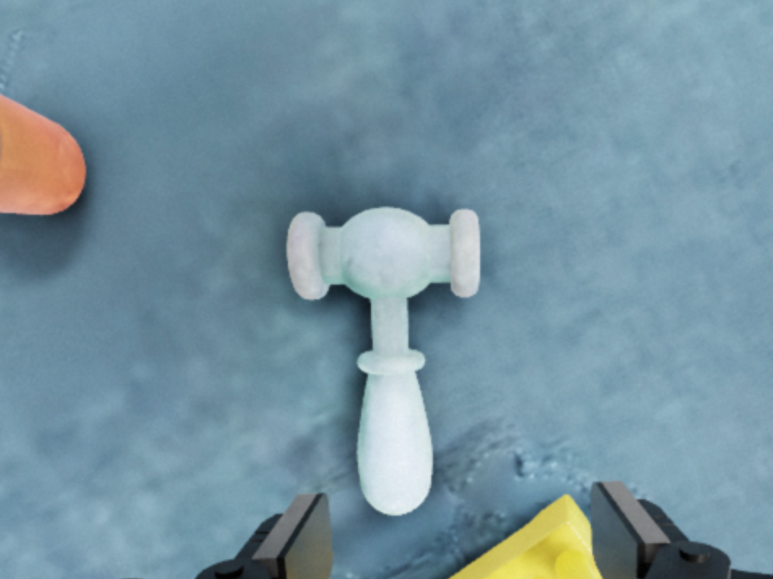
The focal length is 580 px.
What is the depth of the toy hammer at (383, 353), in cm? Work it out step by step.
Actual span ≈ 12.1 cm
Opposite edges: (383, 208), (383, 512)
Span in pixels = 512 - 208 = 304 px
Depth = focal length · actual span / span in pixels = 580 · 12.1 / 304 = 23.1 cm
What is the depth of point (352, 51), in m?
0.236
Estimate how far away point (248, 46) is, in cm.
23.7
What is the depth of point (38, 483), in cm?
26.8
